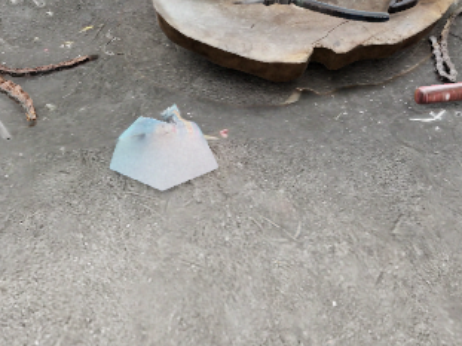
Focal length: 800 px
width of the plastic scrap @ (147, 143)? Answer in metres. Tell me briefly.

About 0.098 metres.

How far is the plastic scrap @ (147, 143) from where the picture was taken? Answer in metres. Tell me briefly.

It's about 0.778 metres away.

